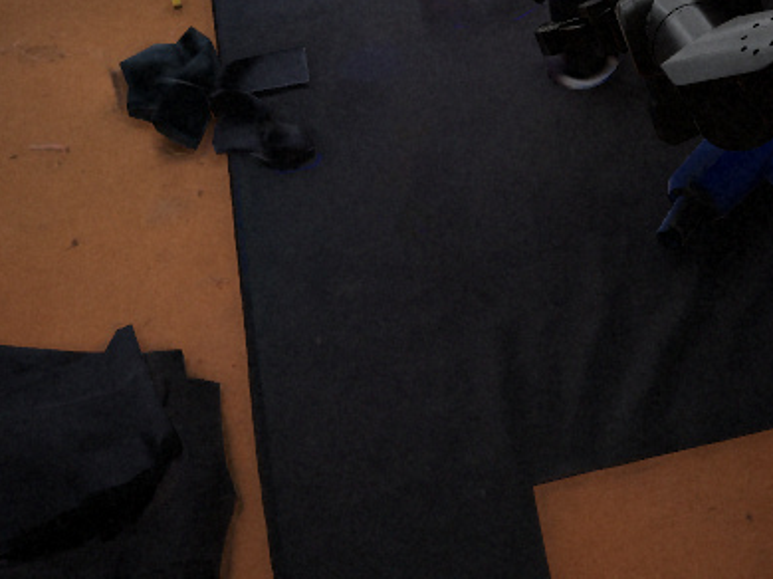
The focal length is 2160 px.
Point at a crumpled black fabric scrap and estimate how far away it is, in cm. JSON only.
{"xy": [173, 106], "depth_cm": 238.9}
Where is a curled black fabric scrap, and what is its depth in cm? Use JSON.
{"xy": [280, 139], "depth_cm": 233.2}
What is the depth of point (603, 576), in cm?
188.8
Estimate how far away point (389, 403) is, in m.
2.063
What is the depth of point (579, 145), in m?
2.285
